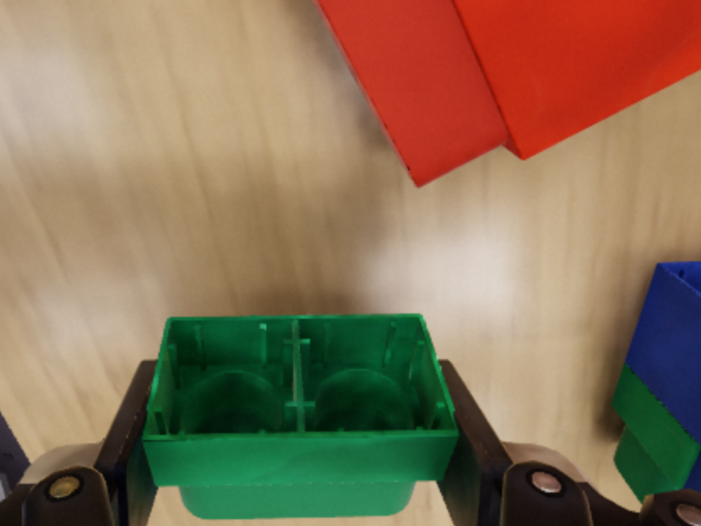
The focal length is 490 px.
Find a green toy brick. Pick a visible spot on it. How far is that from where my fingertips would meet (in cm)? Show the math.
Where the fingertips would meet: pixel (296, 388), depth ≈ 12.7 cm
Green toy brick: pixel (305, 390), depth ≈ 12.3 cm
Ahead = object depth - fingertip depth = 12.3 - 12.7 = -0.4 cm
Right of the fingertips ≈ 0.2 cm
Down from the fingertips ≈ -0.1 cm
Straight-line distance = √(ahead² + right² + down²) = √((-0.4)² + 0.2² + (-0.1)²) = 0.5 cm
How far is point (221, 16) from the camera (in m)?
0.117
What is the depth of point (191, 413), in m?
0.126
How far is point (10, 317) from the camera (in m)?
0.153
